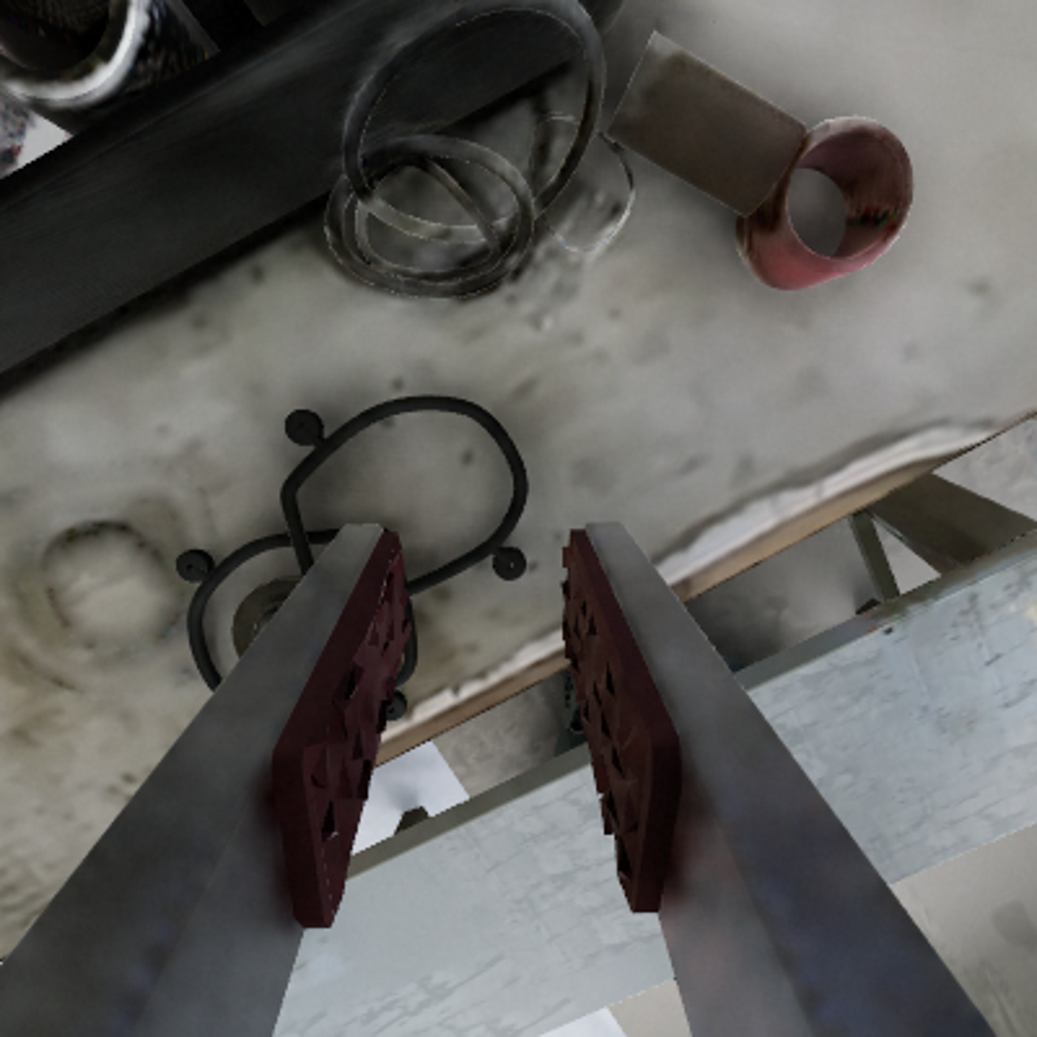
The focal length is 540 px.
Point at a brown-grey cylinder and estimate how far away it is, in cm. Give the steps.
Location: (711, 120)
Endpoints: (614, 119), (899, 234)
Size in the image = sqrt((899 - 614)^2 + (234 - 119)^2) = 307 px
Physical size: about 4.3 cm
Depth = focal length * physical size / size in the image = 540 * 4.3 / 307 = 7.6 cm
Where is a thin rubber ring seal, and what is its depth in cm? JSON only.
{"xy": [187, 561], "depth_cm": 9.3}
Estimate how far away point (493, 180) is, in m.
0.084
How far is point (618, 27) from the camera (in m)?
0.080
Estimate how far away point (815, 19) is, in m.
0.081
